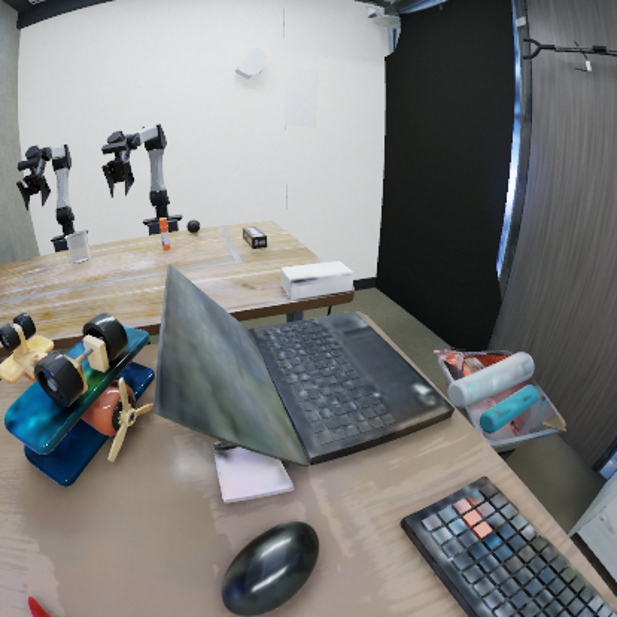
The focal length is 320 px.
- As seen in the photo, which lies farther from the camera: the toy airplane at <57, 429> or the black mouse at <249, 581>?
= toy airplane
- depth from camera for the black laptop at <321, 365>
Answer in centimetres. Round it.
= 48
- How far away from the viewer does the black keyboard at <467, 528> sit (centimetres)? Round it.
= 24
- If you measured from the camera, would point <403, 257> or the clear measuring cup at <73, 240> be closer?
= clear measuring cup at <73, 240>
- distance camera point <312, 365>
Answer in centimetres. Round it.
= 48
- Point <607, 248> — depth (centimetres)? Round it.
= 90
